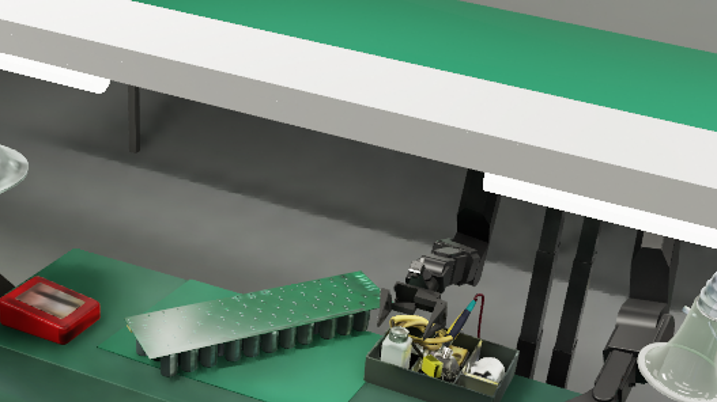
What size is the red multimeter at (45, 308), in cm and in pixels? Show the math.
True span ≈ 19.4 cm
Endpoints: (4, 295), (90, 324)
Apparent span = √((90 - 4)² + (324 - 295)²) = 91 px
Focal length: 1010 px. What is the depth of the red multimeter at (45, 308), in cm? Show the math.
Distance = focal length · true span / apparent span = 1010 · 19.4 / 91 = 215.3 cm
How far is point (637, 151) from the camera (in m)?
0.75
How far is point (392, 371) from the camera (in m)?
2.15
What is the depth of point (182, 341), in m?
2.12
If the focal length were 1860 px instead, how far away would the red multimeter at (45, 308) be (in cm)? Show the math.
Distance = focal length · true span / apparent span = 1860 · 19.4 / 91 = 396.5 cm
